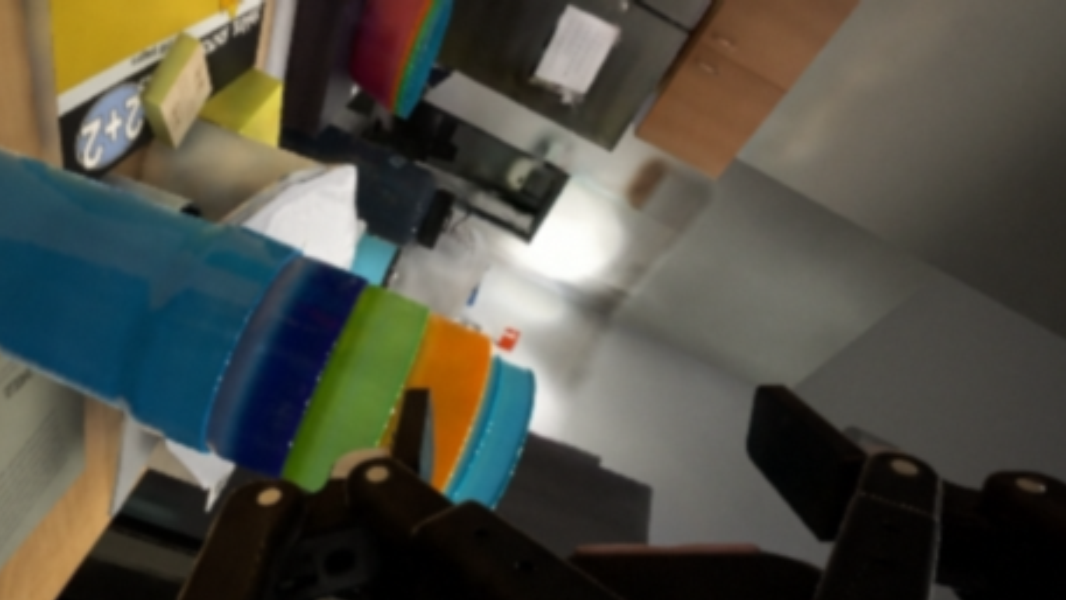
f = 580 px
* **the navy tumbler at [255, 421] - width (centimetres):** 3.0
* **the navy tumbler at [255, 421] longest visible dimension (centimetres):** 8.1
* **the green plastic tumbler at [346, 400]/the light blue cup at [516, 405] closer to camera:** green plastic tumbler
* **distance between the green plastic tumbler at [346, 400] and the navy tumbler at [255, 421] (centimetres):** 3.1
